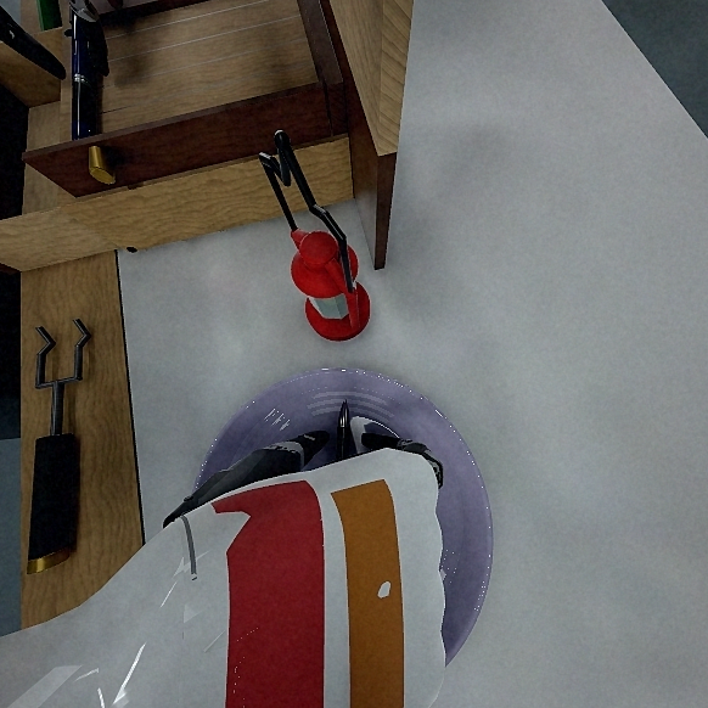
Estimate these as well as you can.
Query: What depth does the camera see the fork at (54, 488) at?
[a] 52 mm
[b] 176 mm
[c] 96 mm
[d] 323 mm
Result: b
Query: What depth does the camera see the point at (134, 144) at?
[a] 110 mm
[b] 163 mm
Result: b
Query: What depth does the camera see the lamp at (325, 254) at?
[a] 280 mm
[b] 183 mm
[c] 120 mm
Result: c
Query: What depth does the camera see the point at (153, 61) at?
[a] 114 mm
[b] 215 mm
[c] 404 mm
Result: b
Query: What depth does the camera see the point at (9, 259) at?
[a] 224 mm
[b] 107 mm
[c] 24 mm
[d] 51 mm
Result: a
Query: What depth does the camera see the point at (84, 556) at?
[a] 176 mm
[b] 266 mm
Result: a
